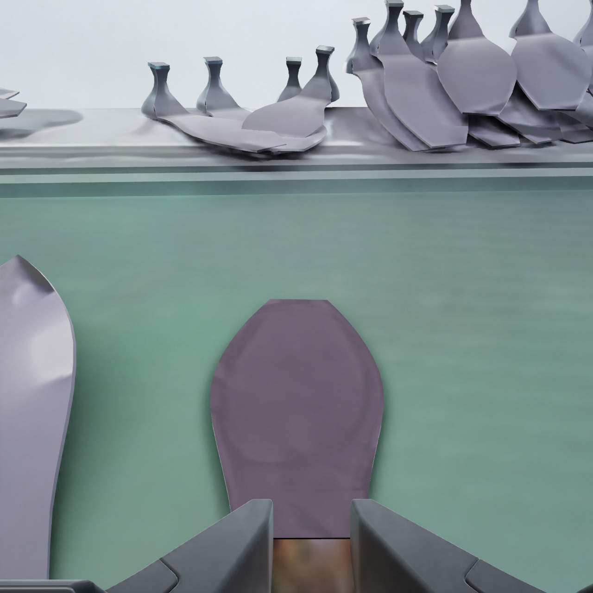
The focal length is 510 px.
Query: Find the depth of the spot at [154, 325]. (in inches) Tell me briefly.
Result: Around 11.0 inches.
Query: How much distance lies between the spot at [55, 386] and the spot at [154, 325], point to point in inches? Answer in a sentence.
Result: They're about 3.2 inches apart.
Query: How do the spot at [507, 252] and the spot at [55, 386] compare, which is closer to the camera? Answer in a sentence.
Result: I'd say the spot at [55, 386].
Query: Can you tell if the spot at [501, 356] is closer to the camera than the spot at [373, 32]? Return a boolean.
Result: True
